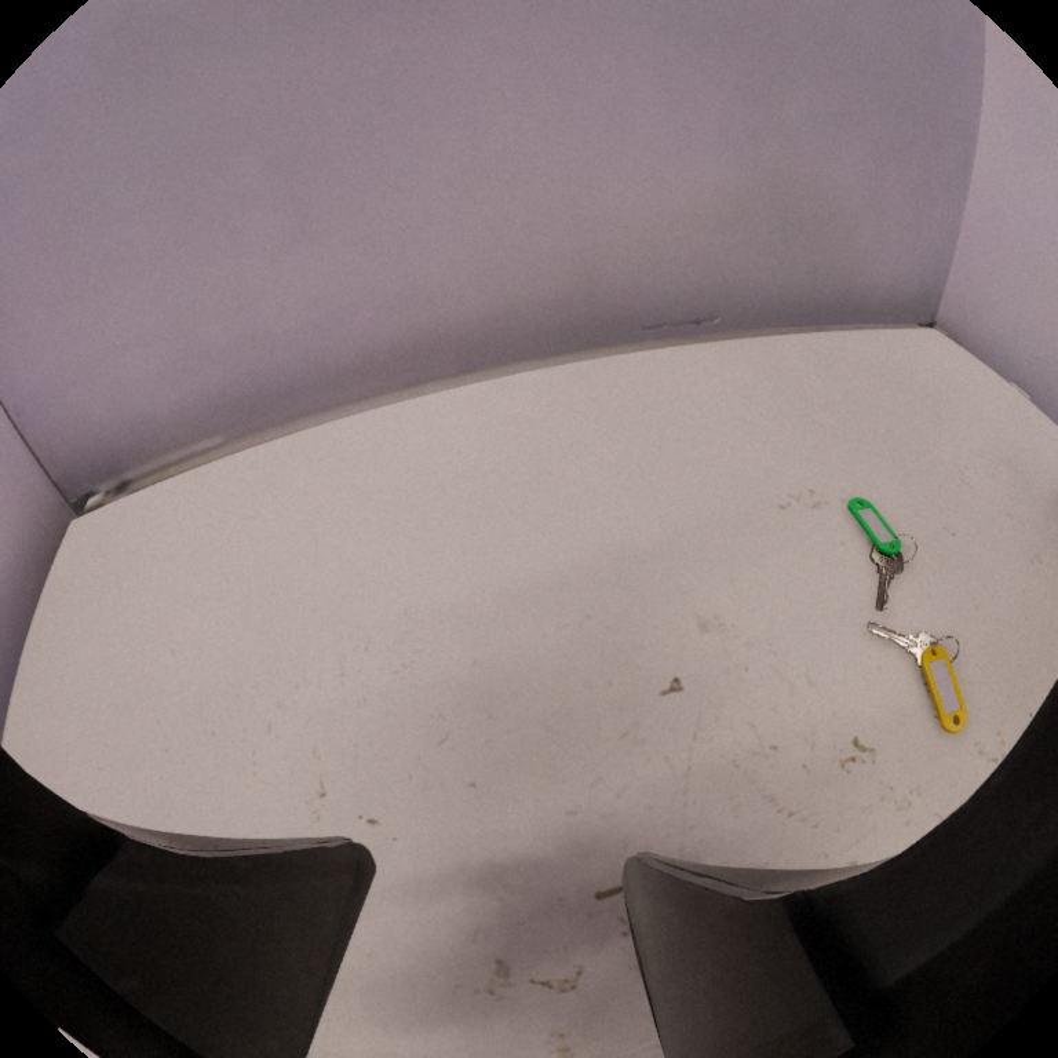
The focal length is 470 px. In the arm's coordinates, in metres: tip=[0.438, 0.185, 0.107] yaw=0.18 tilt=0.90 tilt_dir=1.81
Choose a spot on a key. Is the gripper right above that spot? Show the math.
Key: pixel (896, 566)
Going straight down, the gripper lands at: (523, 860)
Offset right in the picture ≈ 0.220 m
Offset up in the picture ≈ 0.125 m
Picture right, in the arm's axes = (cos(yaw), sin(yaw)) = (cos(0.18), sin(0.18)) = (0.984, 0.179)
Picture up, in the arm's axes = (-sin(yaw), cos(yaw)) = (-0.179, 0.984)
Move = offset right × picture right + offset up × picture up = 0.220 × (0.984, 0.179) + 0.125 × (-0.179, 0.984) = (0.194, 0.162) m
Target = tip + move = (0.438, 0.185) + (0.194, 0.162) = (0.632, 0.347) m
Length of the move = √(0.194² + 0.162²) = 0.253 m
Lined up (within 0.02 m)? 0.253 ≥ 0.02, so no
